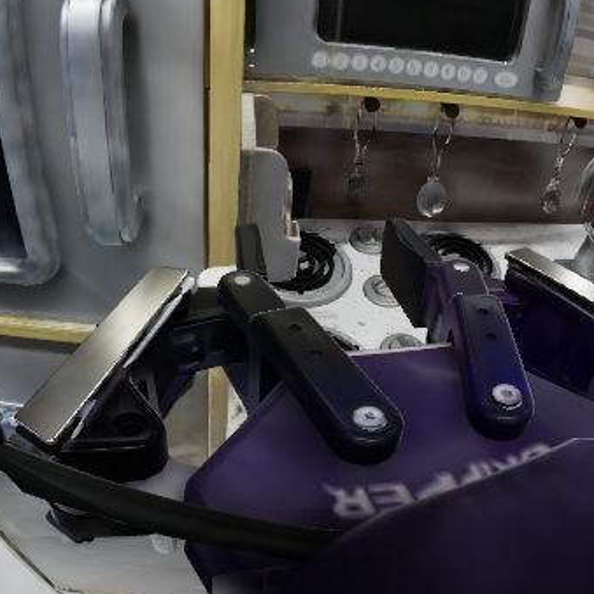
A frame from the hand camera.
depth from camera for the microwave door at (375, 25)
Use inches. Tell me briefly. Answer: Approximately 14.7 inches.
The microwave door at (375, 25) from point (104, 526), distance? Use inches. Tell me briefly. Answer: Somewhere around 16.1 inches.
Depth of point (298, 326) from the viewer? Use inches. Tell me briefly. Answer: About 3.9 inches from the camera.
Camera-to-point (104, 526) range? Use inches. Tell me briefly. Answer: Roughly 3.2 inches.
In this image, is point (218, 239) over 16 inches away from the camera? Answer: no
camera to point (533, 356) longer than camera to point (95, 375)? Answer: yes
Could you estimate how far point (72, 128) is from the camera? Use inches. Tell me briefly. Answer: Looks like 5.8 inches.
